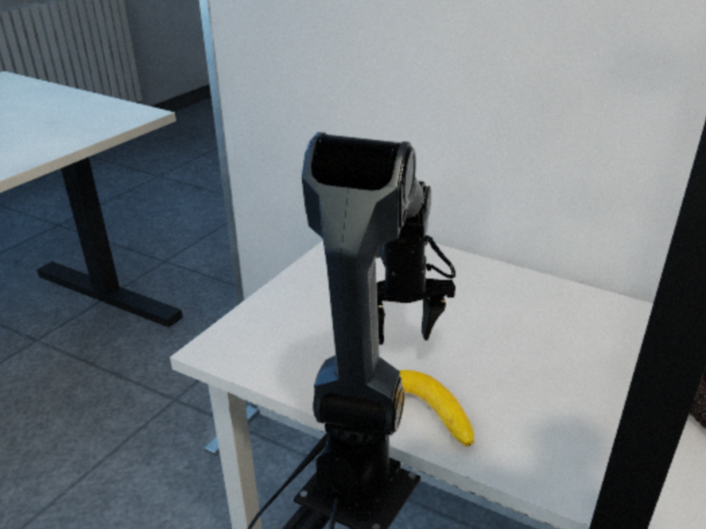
[request] closer one? the yellow banana at 450,404 / the spot at pixel 627,142
Reply in plain English.
[reply] Out of the yellow banana at 450,404 and the spot at pixel 627,142, closest to the camera is the yellow banana at 450,404.
[request] Does the spot at pixel 263,391 appear closer to the camera than the spot at pixel 495,284 in this picture? (yes/no)
[reply] Yes.
[request] depth from camera for the spot at pixel 82,275
Reply in plain English.
[reply] Looking through the camera, the spot at pixel 82,275 is about 269.1 cm away.
[request] What's the distance to the spot at pixel 662,131 from the camera position? Reply in plain English.
[reply] The spot at pixel 662,131 is at a depth of 112.3 cm.
[request] Give me the range from the camera to the spot at pixel 469,315. Reply in plain English.
[reply] Looking through the camera, the spot at pixel 469,315 is about 120.3 cm away.
